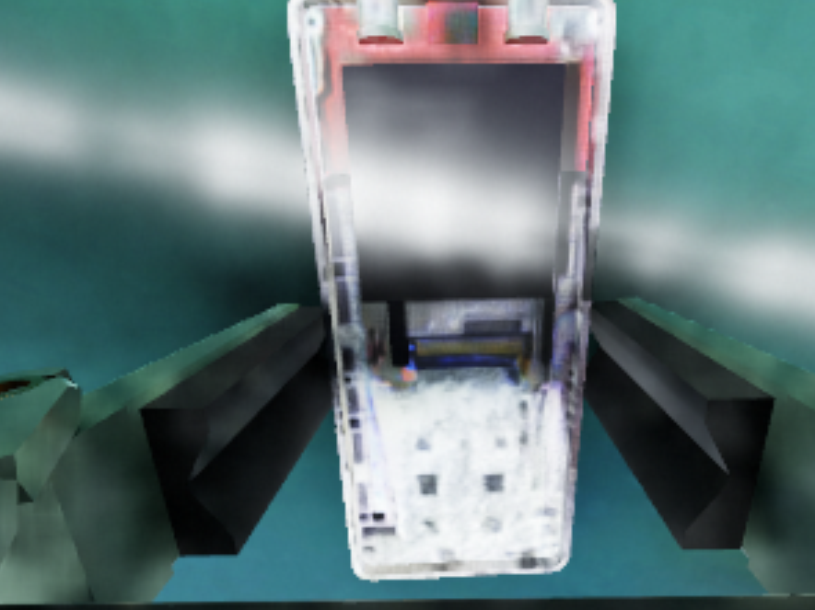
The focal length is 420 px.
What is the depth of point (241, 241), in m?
0.110
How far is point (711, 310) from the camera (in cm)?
11.3
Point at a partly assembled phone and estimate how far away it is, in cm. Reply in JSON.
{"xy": [471, 426], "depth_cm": 10.0}
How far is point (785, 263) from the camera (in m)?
0.108
